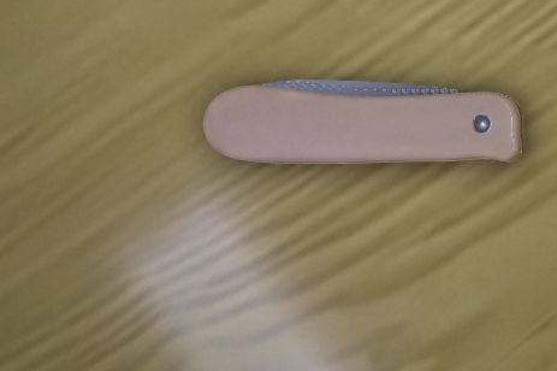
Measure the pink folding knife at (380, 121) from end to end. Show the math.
True size: about 10.1 cm
Edge pixels: (203, 121), (524, 121)
Size in the image = 524 - 203 = 321 px
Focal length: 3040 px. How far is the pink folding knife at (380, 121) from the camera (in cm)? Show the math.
Distance = focal length * true size / size in the image = 3040 * 10.1 / 321 = 95.7 cm
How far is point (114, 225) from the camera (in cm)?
95.4
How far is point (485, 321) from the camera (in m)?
0.915
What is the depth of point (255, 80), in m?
0.943
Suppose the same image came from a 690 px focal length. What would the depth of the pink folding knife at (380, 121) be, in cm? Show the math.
Distance = focal length * true size / size in the image = 690 * 10.1 / 321 = 21.7 cm
